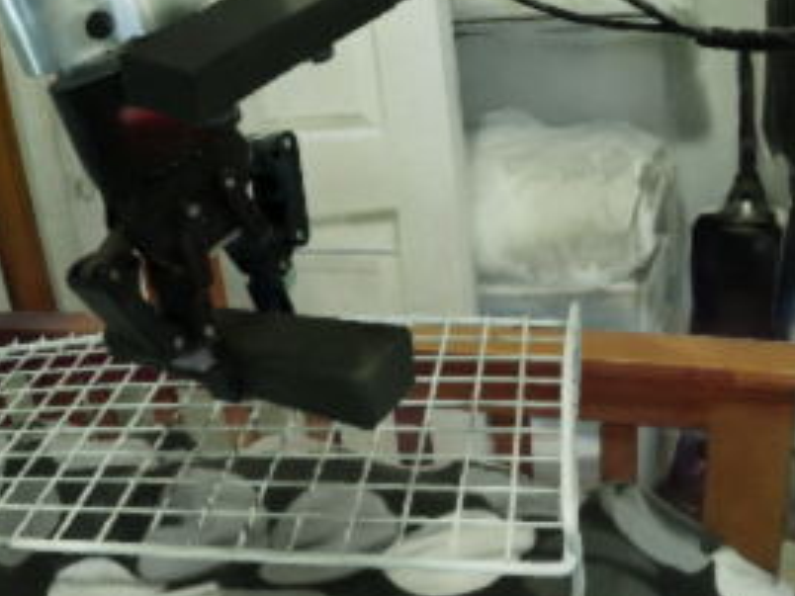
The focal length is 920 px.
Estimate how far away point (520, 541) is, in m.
0.702
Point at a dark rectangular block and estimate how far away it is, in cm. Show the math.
Position in the image: (375, 354)
Endpoints: (234, 362), (414, 380)
Apparent span = √((414 − 234)² + (380 − 362)²) = 181 px
Real span ≈ 8.5 cm
Distance from the camera = focal length × real span ÷ apparent span = 920 × 8.5 ÷ 181 = 43.2 cm
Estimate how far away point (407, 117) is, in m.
1.552
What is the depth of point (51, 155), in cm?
193.0
